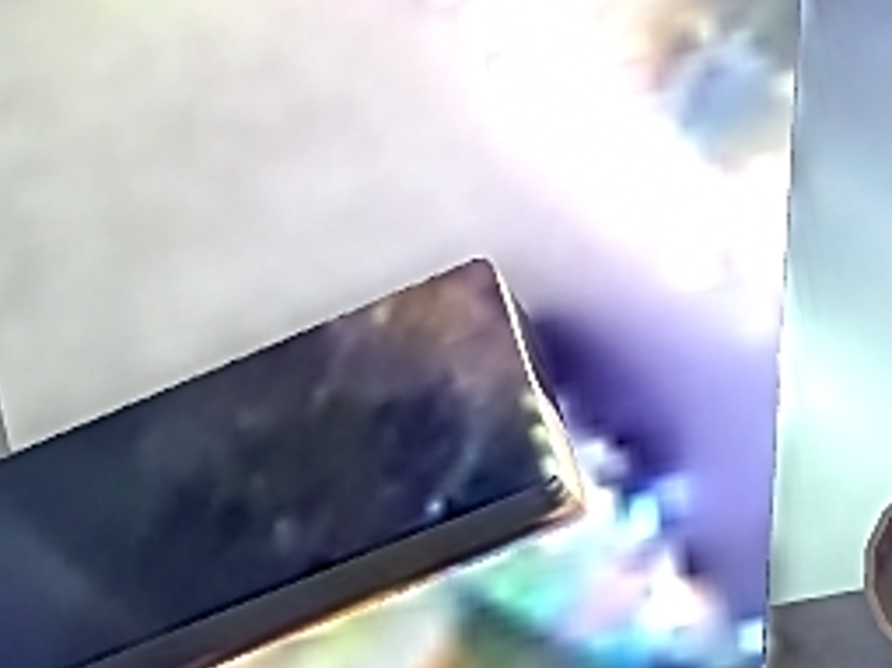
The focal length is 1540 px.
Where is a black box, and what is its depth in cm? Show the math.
Pixel: (43, 603)
Edge pixels: (166, 388), (268, 646)
Span in pixels = √((268 - 166)² + (646 - 388)²) = 277 px
Physical span ≈ 7.4 cm
Depth = focal length × physical span / span in pixels = 1540 × 7.4 / 277 = 41.1 cm
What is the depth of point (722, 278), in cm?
41.9
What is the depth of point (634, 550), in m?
0.400
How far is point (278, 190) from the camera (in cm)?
46.5
